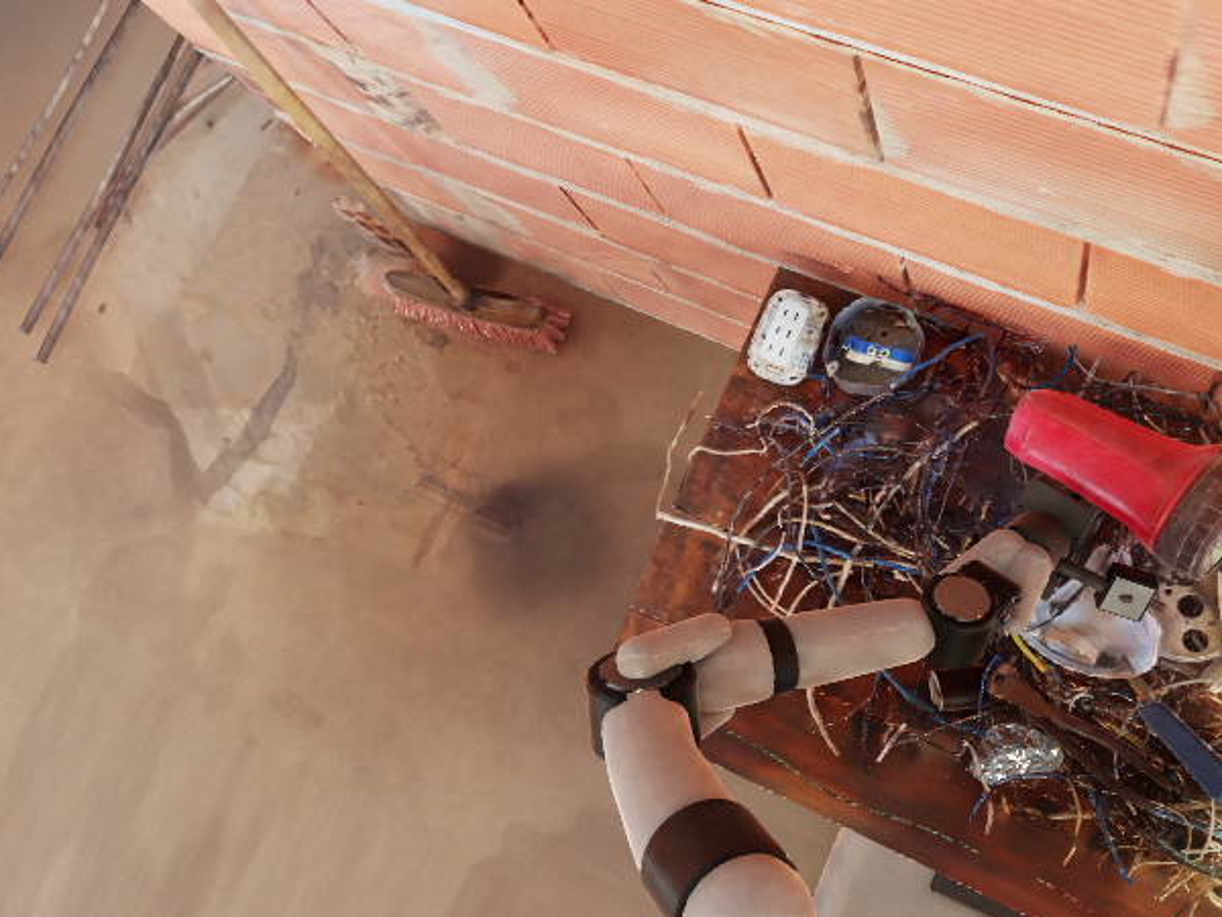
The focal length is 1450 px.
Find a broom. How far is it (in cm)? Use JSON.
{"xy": [477, 318], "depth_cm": 239.1}
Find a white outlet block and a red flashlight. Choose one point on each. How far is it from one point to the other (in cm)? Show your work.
White outlet block: at (781, 343), depth ≈ 149.8 cm
Red flashlight: at (1125, 461), depth ≈ 128.5 cm
Gap across the image ≈ 30.2 cm
Depth gap = 149.8 - 128.5 = 21.3 cm
Total distance = √(gap across the image² + depth gap²) = √(30.2² + 21.3²) = 37.0 cm
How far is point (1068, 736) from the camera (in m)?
1.350
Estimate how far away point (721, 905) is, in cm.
87.0
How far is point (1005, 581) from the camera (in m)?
1.248
